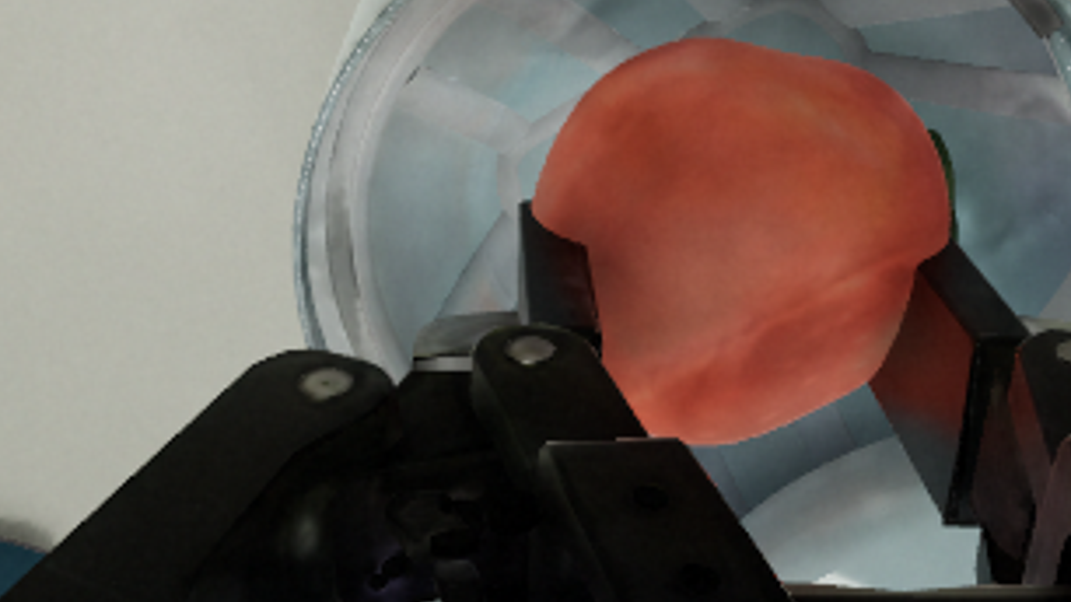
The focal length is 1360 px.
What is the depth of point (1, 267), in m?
0.407
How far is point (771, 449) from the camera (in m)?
0.213
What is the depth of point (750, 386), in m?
0.154
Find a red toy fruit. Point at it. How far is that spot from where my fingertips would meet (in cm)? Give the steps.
Where the fingertips would meet: at (715, 272), depth ≈ 17.2 cm
Red toy fruit: at (743, 218), depth ≈ 14.3 cm
Ahead = object depth - fingertip depth = 14.3 - 17.2 = -2.9 cm
Right of the fingertips ≈ -0.2 cm
Down from the fingertips ≈ -0.9 cm
Total distance = √(ahead² + right² + down²) = √((-2.9)² + (-0.2)² + (-0.9)²) = 3.0 cm
